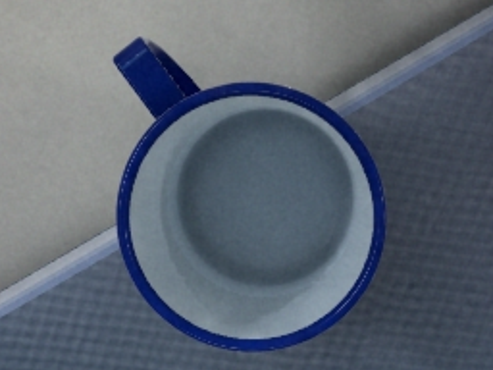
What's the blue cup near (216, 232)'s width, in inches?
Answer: Around 2.8 inches across.
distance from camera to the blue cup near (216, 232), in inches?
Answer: Approximately 11.6 inches.
